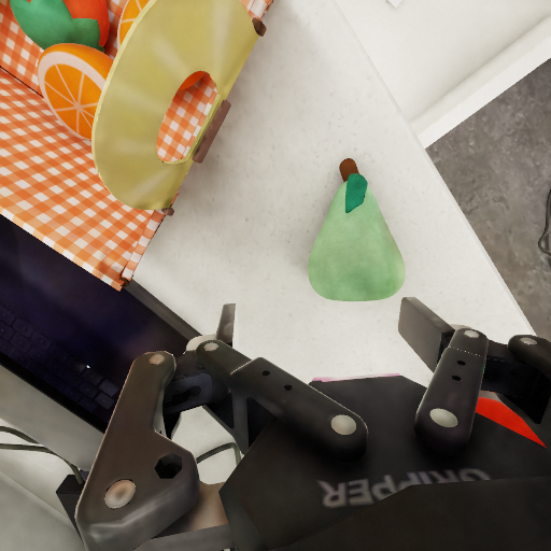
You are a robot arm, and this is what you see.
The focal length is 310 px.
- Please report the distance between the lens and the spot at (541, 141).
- That's 0.947 m.
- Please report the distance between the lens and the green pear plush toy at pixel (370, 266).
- That's 0.187 m.
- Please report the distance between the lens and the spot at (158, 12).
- That's 0.087 m.
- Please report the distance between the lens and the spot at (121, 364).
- That's 0.286 m.
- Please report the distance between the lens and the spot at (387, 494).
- That's 0.066 m.
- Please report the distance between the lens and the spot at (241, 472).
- That's 0.072 m.
